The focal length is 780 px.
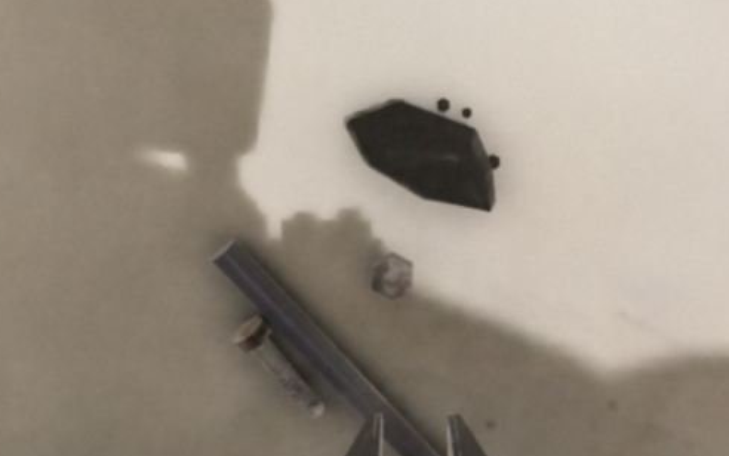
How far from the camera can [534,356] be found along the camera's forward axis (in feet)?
0.715

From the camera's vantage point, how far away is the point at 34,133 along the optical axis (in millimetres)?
201

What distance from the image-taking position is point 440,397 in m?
0.225

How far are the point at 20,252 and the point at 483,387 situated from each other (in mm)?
133

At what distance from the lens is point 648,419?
0.224 m

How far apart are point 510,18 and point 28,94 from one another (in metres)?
0.119

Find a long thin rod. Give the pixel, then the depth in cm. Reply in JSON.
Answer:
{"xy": [359, 399], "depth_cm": 21.6}

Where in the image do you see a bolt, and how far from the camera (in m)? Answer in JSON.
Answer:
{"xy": [255, 339], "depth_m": 0.209}

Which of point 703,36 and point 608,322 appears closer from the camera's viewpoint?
point 703,36

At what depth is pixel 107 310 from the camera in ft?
0.719

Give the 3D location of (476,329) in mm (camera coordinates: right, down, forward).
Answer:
(31, 28, 216)

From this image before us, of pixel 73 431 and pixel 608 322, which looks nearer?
pixel 608 322

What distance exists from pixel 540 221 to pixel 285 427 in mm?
96

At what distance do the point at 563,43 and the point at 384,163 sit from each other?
5.2 cm

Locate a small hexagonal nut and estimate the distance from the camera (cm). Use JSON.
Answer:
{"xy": [378, 283], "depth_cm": 20.7}

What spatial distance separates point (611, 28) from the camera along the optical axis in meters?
0.184

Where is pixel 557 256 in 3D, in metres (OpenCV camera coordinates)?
(0.052, 0.008, 0.206)

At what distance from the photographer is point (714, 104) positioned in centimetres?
18.9

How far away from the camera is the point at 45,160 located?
20.4 cm
